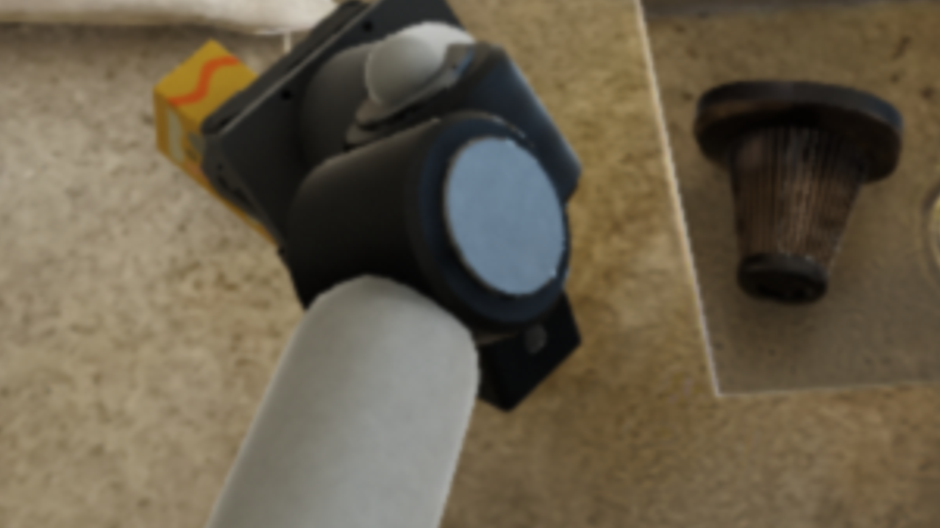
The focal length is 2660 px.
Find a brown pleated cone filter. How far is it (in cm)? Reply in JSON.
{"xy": [791, 214], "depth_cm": 131.9}
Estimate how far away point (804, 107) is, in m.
1.31
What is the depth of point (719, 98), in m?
1.33
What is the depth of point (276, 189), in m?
0.89
